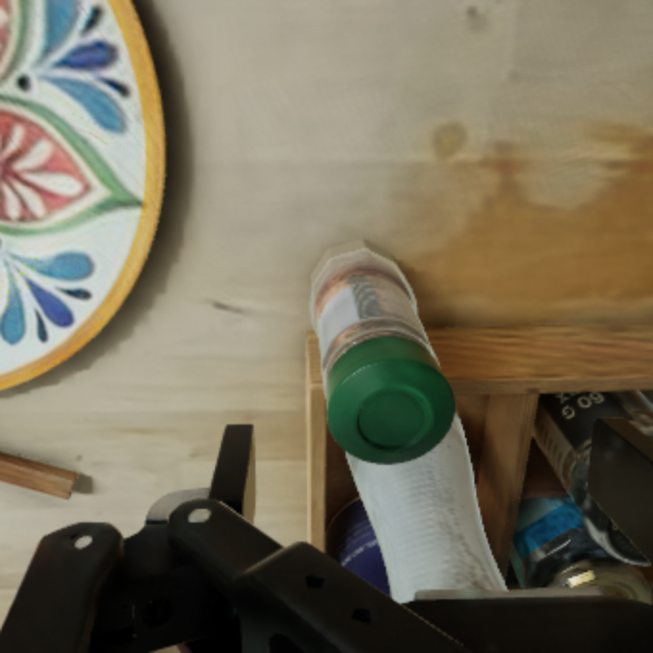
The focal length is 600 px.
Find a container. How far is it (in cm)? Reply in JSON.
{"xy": [373, 296], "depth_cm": 22.7}
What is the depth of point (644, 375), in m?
0.261
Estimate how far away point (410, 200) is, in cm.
27.9
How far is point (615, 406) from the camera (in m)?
0.263
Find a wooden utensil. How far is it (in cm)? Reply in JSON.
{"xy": [62, 483], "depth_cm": 33.1}
